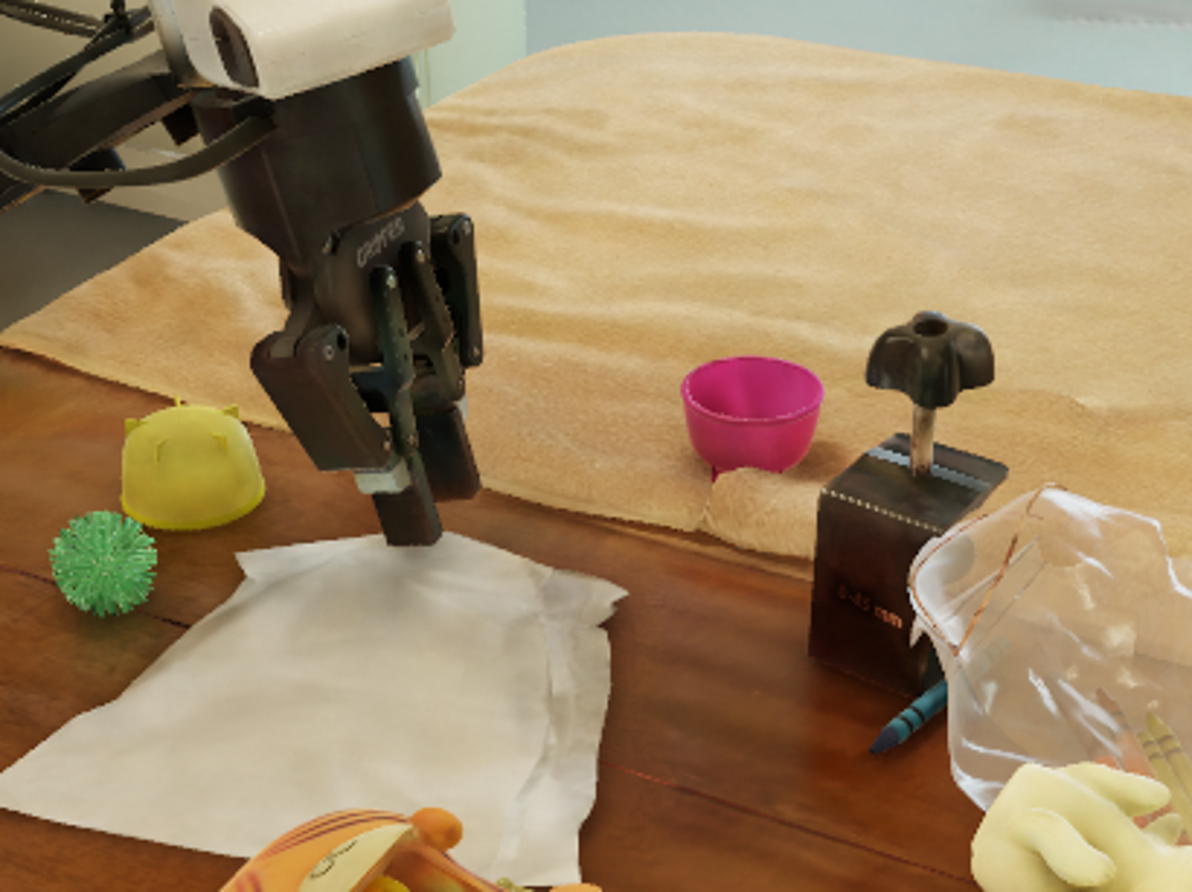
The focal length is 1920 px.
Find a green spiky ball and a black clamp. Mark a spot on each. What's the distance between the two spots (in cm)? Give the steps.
Green spiky ball: at (91, 565), depth ≈ 71.0 cm
Black clamp: at (899, 504), depth ≈ 64.9 cm
Offset in the image plane ≈ 29.0 cm
Depth offset = 71.0 − 64.9 = 6.1 cm
Straight-line distance = √(offset in the image plane² + depth offset²) = √(29.0² + 6.1²) = 29.6 cm
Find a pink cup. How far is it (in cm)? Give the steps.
Position in the image: (731, 393)
Edges: (686, 423), (819, 406)
Size in the image = √((819 − 686)² + (423 − 406)²) = 134 px
True size ≈ 5.4 cm
Distance from the camera = focal length × true size / size in the image = 1920 × 5.4 / 134 = 77.4 cm
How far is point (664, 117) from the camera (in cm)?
118.4
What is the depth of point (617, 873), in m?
0.601
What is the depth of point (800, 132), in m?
1.160
